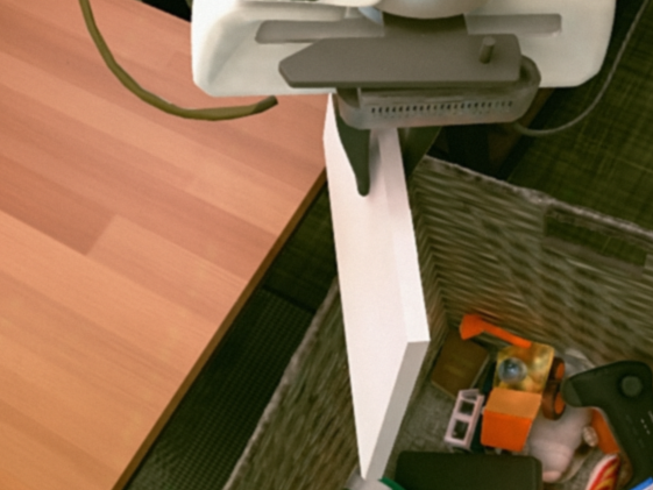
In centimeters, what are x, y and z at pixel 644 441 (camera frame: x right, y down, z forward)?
(32.0, 19.8, 115.0)

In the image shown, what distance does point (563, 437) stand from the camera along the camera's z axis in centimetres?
121.0

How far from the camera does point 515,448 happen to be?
1190 mm

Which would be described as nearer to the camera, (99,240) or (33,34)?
(99,240)

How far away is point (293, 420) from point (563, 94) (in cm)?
58.5

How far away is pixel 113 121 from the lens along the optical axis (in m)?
0.98

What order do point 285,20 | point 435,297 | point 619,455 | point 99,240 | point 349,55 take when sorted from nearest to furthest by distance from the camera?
point 349,55
point 285,20
point 99,240
point 619,455
point 435,297

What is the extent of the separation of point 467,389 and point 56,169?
55.8cm

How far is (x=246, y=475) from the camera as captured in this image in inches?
37.54

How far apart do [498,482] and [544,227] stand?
303mm

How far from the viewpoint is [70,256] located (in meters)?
0.93

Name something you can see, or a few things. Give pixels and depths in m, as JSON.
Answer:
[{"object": "orange toy excavator", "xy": [516, 390], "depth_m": 1.175}, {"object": "gamepad", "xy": [627, 402], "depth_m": 1.154}, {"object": "brown rectangular block", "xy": [449, 369], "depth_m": 1.310}, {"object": "magazine", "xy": [364, 241], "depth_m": 0.672}]

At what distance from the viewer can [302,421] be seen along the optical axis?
1.02 meters

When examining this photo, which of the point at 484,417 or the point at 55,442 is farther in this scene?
the point at 484,417

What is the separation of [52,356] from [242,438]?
33.6cm

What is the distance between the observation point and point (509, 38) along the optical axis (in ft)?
1.61

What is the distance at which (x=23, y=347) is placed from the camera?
90.1 cm

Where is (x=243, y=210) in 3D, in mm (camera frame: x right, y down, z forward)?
(-67, -28, 924)
